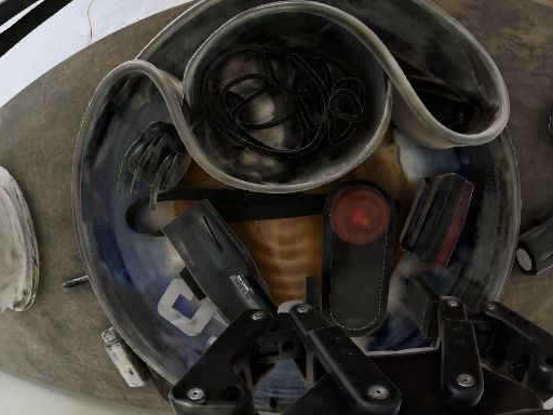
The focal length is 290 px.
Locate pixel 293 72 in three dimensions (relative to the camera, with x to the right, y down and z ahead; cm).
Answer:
(0.8, -8.0, 16.0)

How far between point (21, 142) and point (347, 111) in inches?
12.34

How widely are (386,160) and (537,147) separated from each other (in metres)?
0.14

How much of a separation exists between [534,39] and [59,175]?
422 millimetres

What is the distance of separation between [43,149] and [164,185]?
179 mm

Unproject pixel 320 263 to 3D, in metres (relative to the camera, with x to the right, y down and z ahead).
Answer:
(0.027, 0.035, 0.177)

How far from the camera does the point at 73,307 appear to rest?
0.23 m

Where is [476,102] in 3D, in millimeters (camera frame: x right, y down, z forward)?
(113, -65, 131)

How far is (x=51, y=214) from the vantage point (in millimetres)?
218

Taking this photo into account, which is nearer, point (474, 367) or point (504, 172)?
point (474, 367)

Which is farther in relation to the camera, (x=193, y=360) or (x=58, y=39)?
(x=58, y=39)

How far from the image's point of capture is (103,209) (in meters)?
0.17

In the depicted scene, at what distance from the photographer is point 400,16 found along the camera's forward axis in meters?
0.13

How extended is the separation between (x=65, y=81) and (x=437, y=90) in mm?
293

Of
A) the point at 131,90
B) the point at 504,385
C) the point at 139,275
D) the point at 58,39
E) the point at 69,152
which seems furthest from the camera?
the point at 58,39

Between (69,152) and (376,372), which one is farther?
(69,152)

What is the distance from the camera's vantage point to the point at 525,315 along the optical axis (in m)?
0.17

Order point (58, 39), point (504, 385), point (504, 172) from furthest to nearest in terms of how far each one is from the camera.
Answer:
point (58, 39), point (504, 172), point (504, 385)

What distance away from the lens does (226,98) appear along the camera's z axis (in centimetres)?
16.5

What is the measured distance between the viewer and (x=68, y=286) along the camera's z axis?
0.22 metres

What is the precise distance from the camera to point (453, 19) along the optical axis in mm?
112

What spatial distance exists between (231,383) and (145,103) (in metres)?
0.17

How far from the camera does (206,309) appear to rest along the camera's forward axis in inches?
7.40
